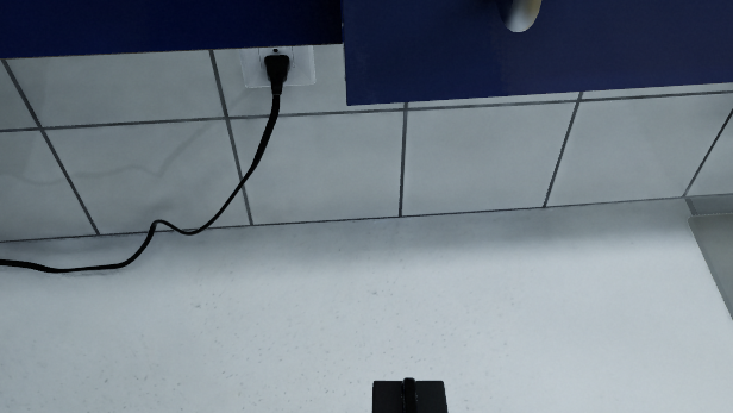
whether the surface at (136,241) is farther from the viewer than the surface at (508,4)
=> yep
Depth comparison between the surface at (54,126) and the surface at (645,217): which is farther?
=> Of the surface at (54,126) and the surface at (645,217), the one farther from the camera is the surface at (645,217).
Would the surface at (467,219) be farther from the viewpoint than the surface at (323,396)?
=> yep
